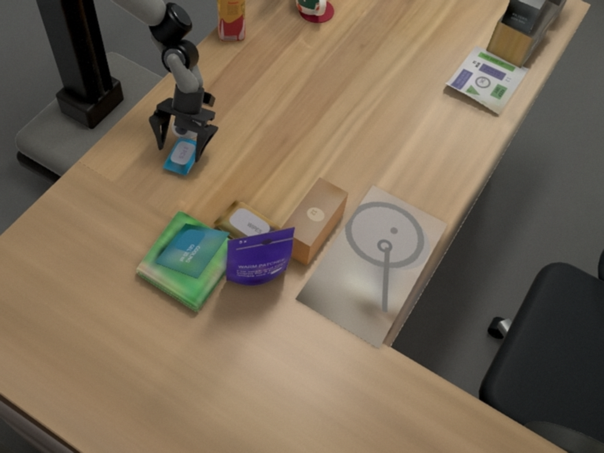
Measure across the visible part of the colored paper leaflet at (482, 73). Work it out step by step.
Real size ~ 13.8 cm
Edge pixels: (463, 62), (513, 91)
Apparent size = sqrt((513 - 463)**2 + (91 - 62)**2) = 58 px
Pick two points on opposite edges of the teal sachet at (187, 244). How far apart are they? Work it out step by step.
Real size ~ 8.3 cm
Edge pixels: (175, 236), (209, 260)
Apparent size = sqrt((209 - 175)**2 + (260 - 236)**2) = 42 px
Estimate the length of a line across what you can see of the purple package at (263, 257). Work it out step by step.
Real size ~ 11.8 cm
Edge pixels: (226, 265), (291, 252)
Apparent size = sqrt((291 - 226)**2 + (265 - 252)**2) = 66 px
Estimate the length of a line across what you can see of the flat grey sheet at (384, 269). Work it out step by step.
Real size ~ 17.5 cm
Edge pixels: (335, 240), (412, 286)
Apparent size = sqrt((412 - 335)**2 + (286 - 240)**2) = 90 px
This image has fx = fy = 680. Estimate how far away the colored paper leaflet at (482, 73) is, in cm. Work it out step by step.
Depth = focal length * real size / apparent size = 680 * 13.8 / 58 = 161.8 cm
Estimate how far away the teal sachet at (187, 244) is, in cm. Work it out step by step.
Depth = focal length * real size / apparent size = 680 * 8.3 / 42 = 134.4 cm
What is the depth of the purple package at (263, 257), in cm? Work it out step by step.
Depth = focal length * real size / apparent size = 680 * 11.8 / 66 = 121.6 cm
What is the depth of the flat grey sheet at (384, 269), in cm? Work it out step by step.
Depth = focal length * real size / apparent size = 680 * 17.5 / 90 = 132.2 cm
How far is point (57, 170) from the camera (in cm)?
204.8
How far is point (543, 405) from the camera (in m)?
1.537
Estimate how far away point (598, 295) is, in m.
1.696
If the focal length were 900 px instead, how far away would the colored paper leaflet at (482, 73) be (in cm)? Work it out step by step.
Depth = focal length * real size / apparent size = 900 * 13.8 / 58 = 214.1 cm
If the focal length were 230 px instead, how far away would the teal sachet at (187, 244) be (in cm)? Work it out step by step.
Depth = focal length * real size / apparent size = 230 * 8.3 / 42 = 45.5 cm
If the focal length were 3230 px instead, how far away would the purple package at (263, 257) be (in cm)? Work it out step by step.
Depth = focal length * real size / apparent size = 3230 * 11.8 / 66 = 577.5 cm
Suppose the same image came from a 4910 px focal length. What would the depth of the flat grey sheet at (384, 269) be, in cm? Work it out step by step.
Depth = focal length * real size / apparent size = 4910 * 17.5 / 90 = 954.7 cm
